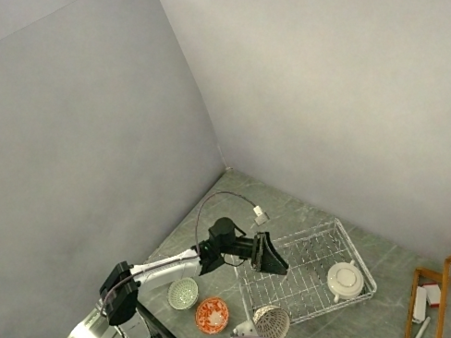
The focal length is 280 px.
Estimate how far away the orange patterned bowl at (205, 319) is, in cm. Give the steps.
Actual size: about 11.6 cm
Edges: (195, 315), (229, 315)
Apparent size = 229 - 195 = 34 px
Depth = focal length * actual size / apparent size = 280 * 11.6 / 34 = 95.5 cm
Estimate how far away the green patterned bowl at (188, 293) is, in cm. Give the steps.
Actual size: about 11.2 cm
Edges: (167, 293), (198, 293)
Apparent size = 198 - 167 = 31 px
Depth = focal length * actual size / apparent size = 280 * 11.2 / 31 = 101.2 cm
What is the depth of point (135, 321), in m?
0.768
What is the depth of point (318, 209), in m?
1.191
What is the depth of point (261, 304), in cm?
100.1
